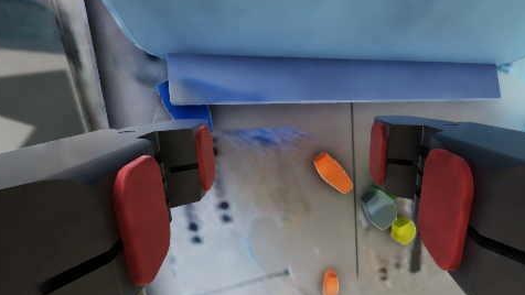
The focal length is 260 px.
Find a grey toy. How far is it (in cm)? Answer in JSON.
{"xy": [373, 200], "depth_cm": 24.9}
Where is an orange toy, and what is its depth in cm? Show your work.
Location: (335, 174)
Opposite edges: (316, 156), (349, 190)
Size in pixels = √((349 − 316)² + (190 − 156)²) = 47 px
Physical size ≈ 4.4 cm
Distance from the camera = focal length × physical size / size in pixels = 260 × 4.4 / 47 = 24.3 cm
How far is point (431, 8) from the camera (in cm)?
14.6
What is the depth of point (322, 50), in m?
0.180
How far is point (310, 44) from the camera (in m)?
0.171
